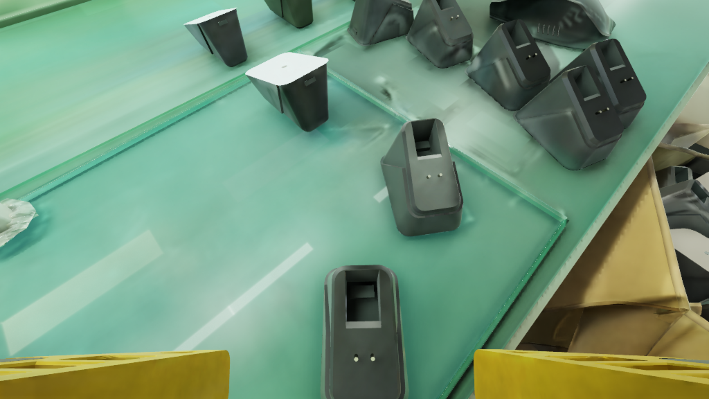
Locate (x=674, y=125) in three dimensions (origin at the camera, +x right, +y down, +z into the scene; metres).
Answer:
(0.492, -0.113, 0.425)

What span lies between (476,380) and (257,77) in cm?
21.2

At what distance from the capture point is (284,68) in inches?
7.94

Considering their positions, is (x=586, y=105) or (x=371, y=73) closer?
(x=586, y=105)

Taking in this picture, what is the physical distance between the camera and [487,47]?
0.236 m

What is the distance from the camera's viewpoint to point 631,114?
8.28 inches

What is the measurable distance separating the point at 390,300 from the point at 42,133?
34.2cm

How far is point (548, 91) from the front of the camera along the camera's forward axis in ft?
0.660

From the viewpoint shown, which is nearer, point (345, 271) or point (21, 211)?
point (345, 271)

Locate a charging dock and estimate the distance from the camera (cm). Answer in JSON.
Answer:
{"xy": [356, 327], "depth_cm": 11.3}

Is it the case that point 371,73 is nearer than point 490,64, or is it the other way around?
point 490,64

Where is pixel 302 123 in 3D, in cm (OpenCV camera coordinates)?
(-4.0, -5.7, 21.0)

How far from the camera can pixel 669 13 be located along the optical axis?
312 mm

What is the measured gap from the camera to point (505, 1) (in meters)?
0.283

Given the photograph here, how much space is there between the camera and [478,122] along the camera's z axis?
0.751 feet

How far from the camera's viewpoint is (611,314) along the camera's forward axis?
236 millimetres

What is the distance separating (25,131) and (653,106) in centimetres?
55.4

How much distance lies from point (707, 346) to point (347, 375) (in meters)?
0.250
